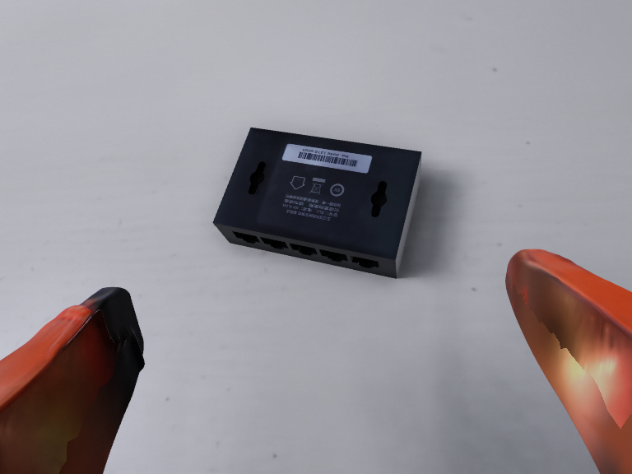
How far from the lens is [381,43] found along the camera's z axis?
0.890ft

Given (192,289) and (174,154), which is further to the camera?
(174,154)

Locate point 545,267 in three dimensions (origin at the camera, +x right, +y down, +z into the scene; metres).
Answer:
(0.054, 0.007, 0.114)

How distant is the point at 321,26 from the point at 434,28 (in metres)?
0.065

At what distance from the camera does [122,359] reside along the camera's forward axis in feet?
0.379

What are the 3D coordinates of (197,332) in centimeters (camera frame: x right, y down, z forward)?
(-5.4, 4.3, 22.0)

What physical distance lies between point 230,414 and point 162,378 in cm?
3.6

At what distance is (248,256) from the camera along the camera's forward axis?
231 millimetres

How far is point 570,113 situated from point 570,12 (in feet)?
0.214

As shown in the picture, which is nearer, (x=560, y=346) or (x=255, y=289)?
(x=560, y=346)

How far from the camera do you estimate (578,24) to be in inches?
9.98

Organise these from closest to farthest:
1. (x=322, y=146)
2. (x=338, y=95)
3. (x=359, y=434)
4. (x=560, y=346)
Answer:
1. (x=560, y=346)
2. (x=359, y=434)
3. (x=322, y=146)
4. (x=338, y=95)

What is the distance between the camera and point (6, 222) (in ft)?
0.870

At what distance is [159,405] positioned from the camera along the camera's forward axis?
0.210m

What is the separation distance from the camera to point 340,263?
0.217 m

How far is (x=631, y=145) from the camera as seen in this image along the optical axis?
0.221 metres

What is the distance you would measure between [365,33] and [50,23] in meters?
0.216
